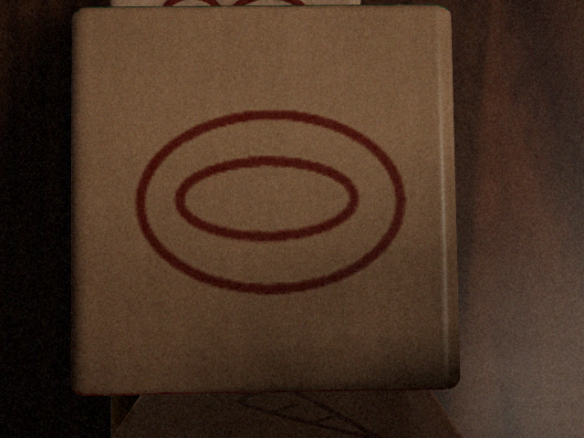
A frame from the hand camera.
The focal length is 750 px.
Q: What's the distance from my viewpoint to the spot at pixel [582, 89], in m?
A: Roughly 0.117 m
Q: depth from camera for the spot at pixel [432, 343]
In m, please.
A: Roughly 0.056 m
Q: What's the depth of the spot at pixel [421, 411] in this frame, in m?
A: Roughly 0.068 m
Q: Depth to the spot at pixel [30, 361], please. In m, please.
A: Roughly 0.117 m
